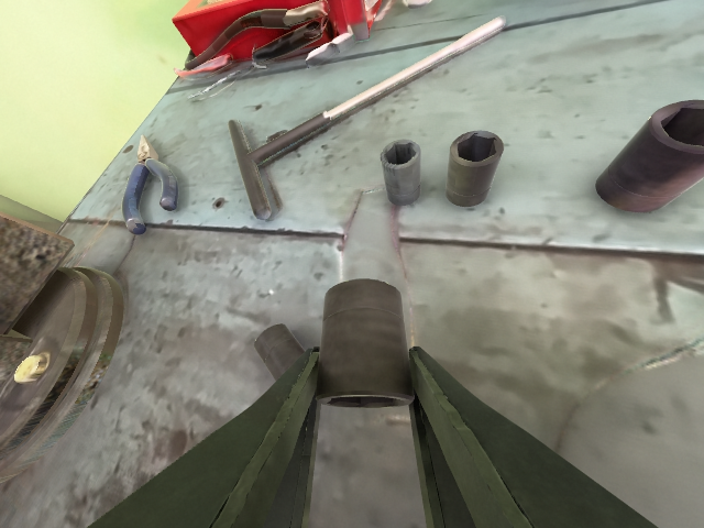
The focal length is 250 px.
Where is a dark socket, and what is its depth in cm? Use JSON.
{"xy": [360, 339], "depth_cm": 7.6}
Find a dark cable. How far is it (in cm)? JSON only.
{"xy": [246, 22], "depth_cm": 30.3}
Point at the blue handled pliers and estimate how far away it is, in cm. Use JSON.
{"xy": [147, 161], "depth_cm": 28.1}
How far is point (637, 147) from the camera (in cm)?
12.2
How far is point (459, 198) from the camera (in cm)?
16.3
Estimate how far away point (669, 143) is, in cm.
10.9
